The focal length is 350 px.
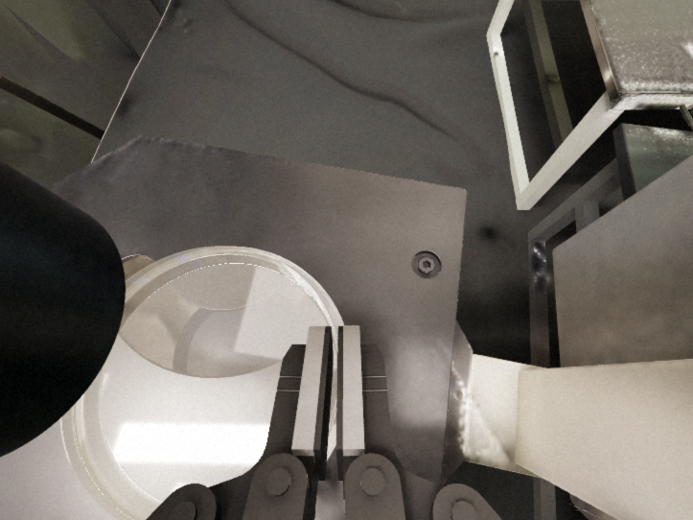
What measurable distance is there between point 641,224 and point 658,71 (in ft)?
0.561

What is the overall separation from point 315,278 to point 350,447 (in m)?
0.074

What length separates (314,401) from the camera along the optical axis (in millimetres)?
90

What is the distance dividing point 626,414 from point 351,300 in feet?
0.294

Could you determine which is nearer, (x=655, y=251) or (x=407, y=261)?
(x=655, y=251)

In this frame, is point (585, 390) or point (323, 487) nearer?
point (585, 390)

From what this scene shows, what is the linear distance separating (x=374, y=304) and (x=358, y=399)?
54 millimetres

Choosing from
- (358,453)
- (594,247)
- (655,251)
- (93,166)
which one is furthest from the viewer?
(93,166)

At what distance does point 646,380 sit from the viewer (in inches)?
2.97

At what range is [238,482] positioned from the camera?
3.16 inches

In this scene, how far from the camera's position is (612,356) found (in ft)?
0.398

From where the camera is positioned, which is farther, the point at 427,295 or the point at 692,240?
the point at 427,295

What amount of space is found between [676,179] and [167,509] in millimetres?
159

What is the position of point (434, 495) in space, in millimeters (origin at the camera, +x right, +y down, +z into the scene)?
(19, 52, 77)

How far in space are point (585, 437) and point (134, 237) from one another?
177mm

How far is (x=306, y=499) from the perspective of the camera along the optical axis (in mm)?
75

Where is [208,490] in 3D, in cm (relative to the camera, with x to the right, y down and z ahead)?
(-2.9, 4.8, 7.5)

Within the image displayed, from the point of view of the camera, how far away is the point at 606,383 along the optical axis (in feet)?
0.289

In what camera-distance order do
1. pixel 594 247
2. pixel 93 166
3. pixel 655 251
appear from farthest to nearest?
pixel 93 166
pixel 594 247
pixel 655 251

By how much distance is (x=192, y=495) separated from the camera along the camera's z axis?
0.074 meters

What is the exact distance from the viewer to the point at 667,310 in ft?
0.336

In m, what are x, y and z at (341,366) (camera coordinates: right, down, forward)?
(-0.001, 0.029, 0.097)

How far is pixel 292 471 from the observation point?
77mm
